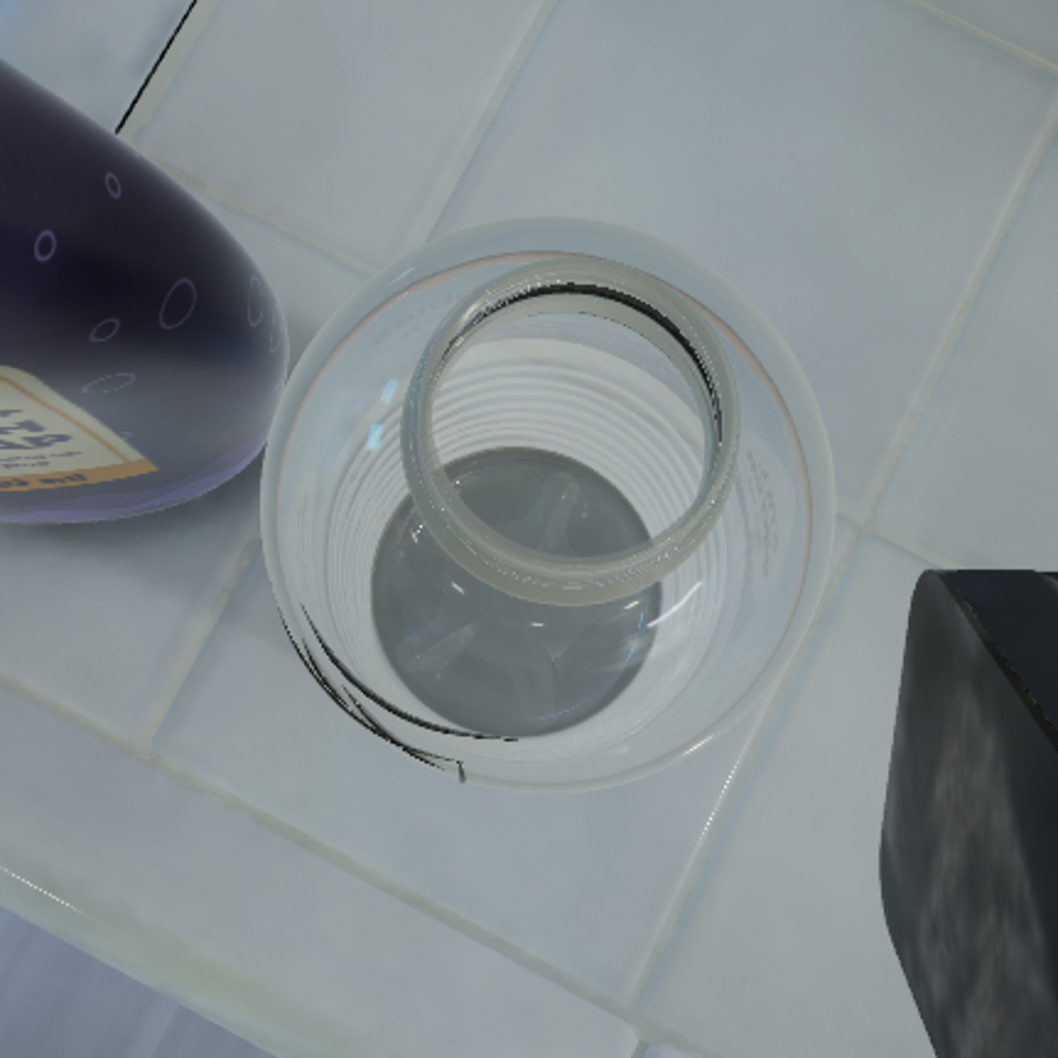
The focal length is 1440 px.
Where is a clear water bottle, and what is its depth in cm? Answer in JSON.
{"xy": [499, 425], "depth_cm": 26.9}
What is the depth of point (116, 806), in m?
0.291
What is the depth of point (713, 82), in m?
0.319
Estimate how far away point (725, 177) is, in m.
0.316
